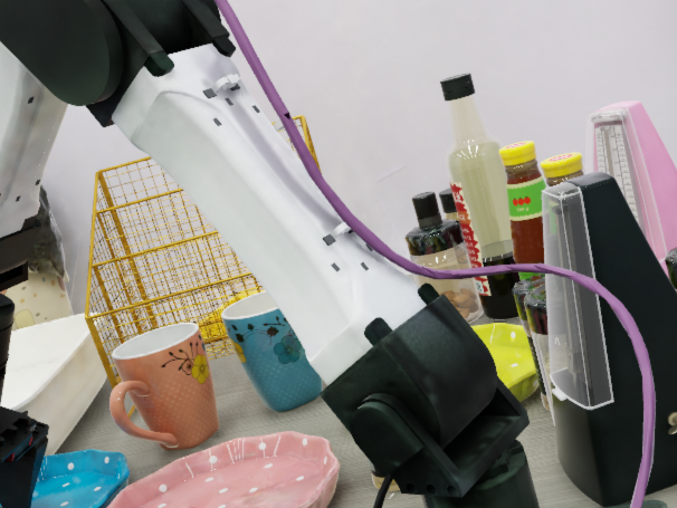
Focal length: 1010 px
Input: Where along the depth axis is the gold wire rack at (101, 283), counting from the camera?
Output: Around 111.7 centimetres.
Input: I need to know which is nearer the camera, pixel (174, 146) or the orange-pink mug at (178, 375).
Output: Pixel (174, 146) is the nearer one.
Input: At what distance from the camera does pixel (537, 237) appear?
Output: Looks like 88.9 centimetres.
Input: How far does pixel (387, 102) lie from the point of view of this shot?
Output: I'd estimate 131.3 centimetres.
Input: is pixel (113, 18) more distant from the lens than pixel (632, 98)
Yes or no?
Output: No.
